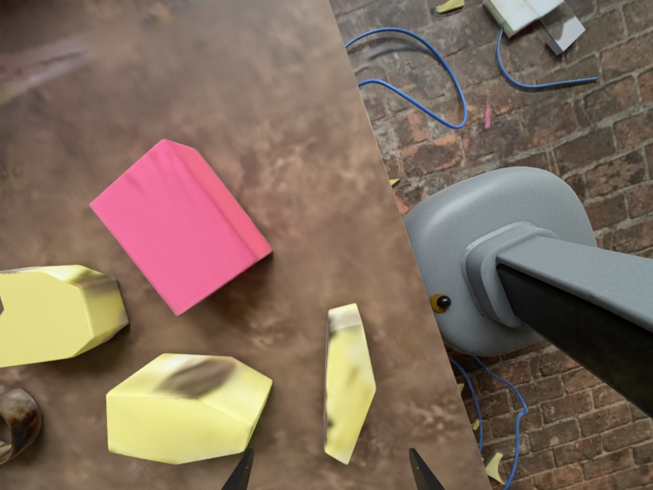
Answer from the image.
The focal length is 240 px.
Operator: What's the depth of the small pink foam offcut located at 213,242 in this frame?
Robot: The z-distance from the camera to the small pink foam offcut located at 213,242 is 5.9 inches.
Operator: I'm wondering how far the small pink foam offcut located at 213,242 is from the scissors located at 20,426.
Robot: The small pink foam offcut located at 213,242 lies at a distance from the scissors located at 20,426 of about 8.9 inches.
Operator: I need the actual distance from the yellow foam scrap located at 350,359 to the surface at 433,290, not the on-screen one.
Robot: The vector from the yellow foam scrap located at 350,359 to the surface at 433,290 has a length of 24.7 inches.
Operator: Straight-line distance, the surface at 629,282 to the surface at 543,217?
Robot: The 3D distance between the surface at 629,282 and the surface at 543,217 comes to 15.3 inches.
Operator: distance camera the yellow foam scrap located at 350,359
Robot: The estimated depth of the yellow foam scrap located at 350,359 from the camera is 6.6 inches.
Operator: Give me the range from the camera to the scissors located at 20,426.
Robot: From where the picture was taken, the scissors located at 20,426 is about 7.4 inches away.
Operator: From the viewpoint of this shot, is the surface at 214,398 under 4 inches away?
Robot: no
